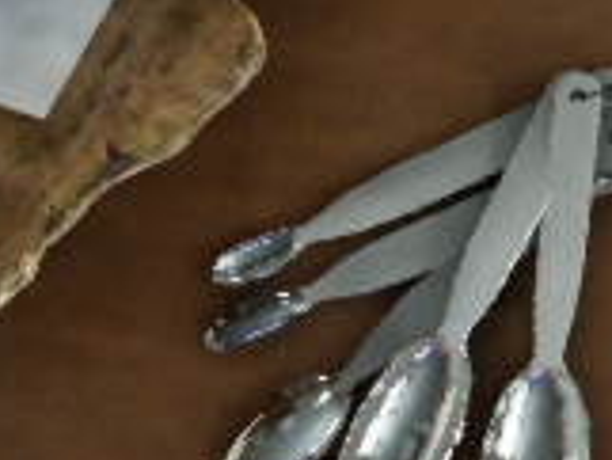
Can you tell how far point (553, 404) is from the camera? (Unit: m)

Somewhere near 0.418 m.

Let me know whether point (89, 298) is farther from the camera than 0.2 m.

Yes.

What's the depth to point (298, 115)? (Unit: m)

0.454 m.

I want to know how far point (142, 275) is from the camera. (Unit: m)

Estimated at 0.453 m.

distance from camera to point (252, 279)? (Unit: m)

It's about 0.440 m away.

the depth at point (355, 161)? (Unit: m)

The camera is 0.447 m from point (355, 161).

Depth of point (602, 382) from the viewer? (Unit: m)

Roughly 0.422 m.

